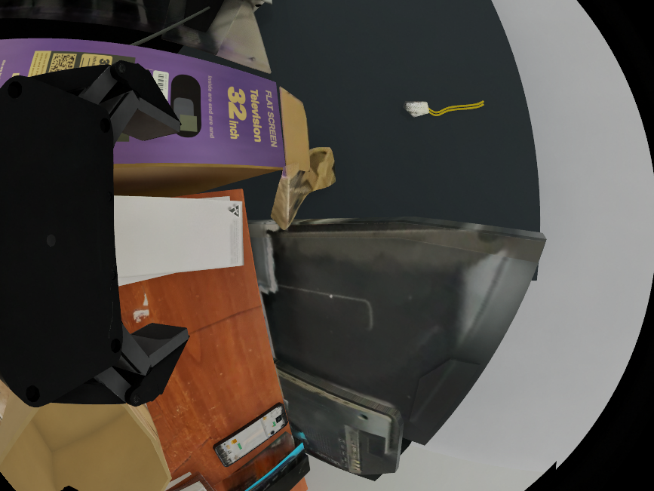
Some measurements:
Operator: Tell me how far into the scene the opened phone chassis located at (224, 452) sits, measured from the camera. (Unit: metres)
Robot: Roughly 0.334 m.
Operator: From this vantage point, how far off is the television located at (388, 277), in metres?
Robot: Roughly 0.298 m.
Operator: If I drew a straight line from the opened phone chassis located at (224, 452) to the television located at (388, 277), how long would it be, in metres?
Robot: Roughly 0.396 m.
Operator: How far off is the black rectangular slab located at (287, 483) from whoever took this picture, in metres?
Robot: Roughly 0.371 m.
Operator: Determine the distance from the black rectangular slab located at (287, 483) to pixel (137, 397). (Unit: metres)
Robot: Roughly 0.495 m.
